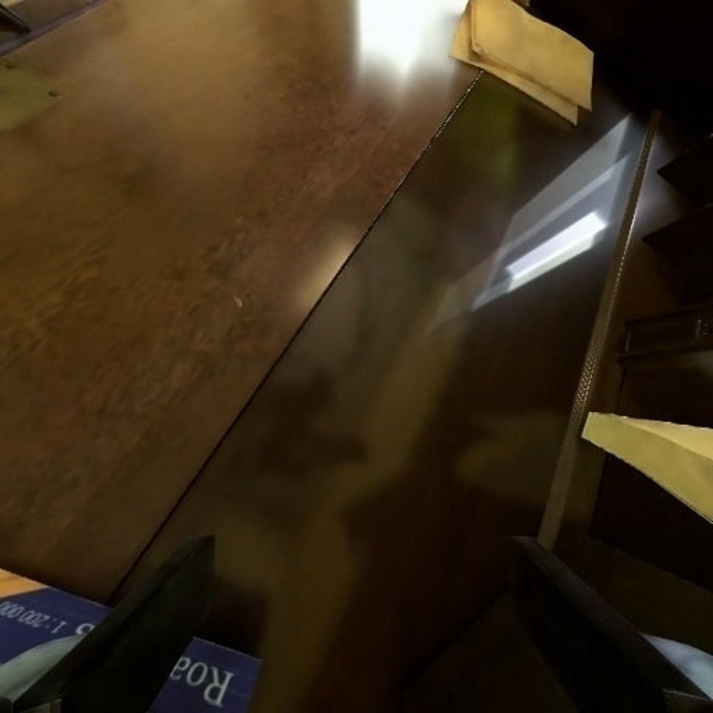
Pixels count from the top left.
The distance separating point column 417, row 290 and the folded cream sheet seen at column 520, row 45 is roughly 13.1 in.
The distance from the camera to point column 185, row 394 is 5.5 in.
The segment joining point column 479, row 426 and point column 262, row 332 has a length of 6.6 in.
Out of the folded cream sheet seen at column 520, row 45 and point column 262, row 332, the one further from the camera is the folded cream sheet seen at column 520, row 45.
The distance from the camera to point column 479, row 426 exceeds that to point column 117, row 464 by 1.9 in.
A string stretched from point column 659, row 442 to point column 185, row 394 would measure 11.3 in.
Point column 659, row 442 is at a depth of 5.7 in.
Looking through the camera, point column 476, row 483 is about 6.5 in away.
